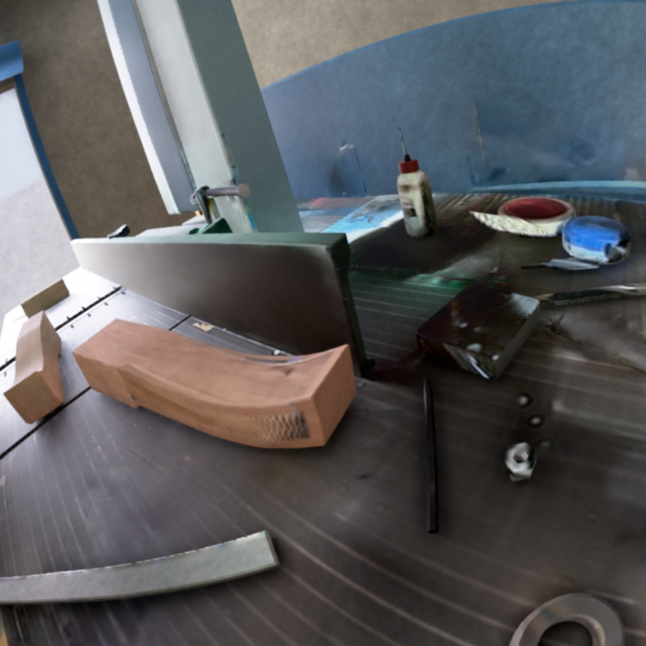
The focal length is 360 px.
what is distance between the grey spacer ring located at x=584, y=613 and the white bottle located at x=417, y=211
~40.1 cm.
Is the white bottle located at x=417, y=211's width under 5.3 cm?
Yep.
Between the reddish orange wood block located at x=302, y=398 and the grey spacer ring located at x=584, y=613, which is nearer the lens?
The grey spacer ring.
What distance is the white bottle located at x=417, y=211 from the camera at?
~40.7 cm.
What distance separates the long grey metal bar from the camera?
~13.5 cm.
